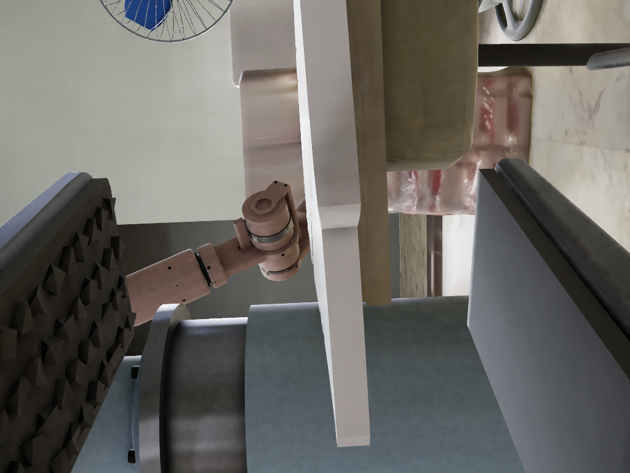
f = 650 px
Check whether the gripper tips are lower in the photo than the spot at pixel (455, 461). No
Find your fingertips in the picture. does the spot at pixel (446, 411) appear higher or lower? Lower
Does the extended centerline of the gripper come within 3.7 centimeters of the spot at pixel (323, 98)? Yes
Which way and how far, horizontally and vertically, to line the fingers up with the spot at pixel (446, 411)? 9.4 centimeters right and 26.0 centimeters down
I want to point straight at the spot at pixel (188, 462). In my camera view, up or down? Down
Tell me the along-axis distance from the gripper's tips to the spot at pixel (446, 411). Approx. 28.1 centimeters
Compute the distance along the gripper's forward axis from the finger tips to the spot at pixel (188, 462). Approx. 27.1 centimeters
